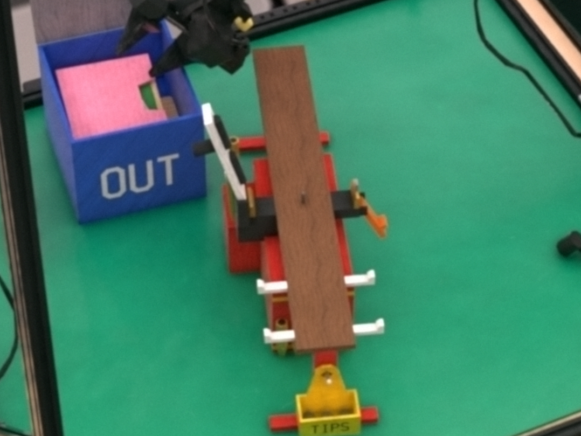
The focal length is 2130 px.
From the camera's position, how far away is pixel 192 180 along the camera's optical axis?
258.1 centimetres

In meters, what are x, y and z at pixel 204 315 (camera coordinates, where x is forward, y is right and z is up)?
(2.481, -0.100, -0.113)

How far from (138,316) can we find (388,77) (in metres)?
0.505

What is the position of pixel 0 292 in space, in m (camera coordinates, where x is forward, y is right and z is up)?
(2.504, -0.340, -0.088)

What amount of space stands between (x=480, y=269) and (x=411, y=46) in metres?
0.395

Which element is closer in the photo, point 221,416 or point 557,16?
point 221,416

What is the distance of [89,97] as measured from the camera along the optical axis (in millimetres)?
2567

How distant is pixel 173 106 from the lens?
2634 millimetres

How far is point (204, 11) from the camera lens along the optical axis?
2456mm

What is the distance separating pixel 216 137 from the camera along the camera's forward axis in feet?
7.541

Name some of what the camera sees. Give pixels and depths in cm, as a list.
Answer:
- yellow tip box (329,395): 232.1 cm

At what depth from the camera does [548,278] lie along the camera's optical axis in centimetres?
252.0

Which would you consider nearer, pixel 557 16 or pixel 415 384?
pixel 415 384

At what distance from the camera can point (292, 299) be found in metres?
2.312

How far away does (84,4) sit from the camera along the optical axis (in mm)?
2577

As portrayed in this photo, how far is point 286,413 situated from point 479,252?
1.095 feet

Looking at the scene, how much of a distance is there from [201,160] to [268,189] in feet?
0.408

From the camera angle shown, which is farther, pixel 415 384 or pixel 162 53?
pixel 162 53
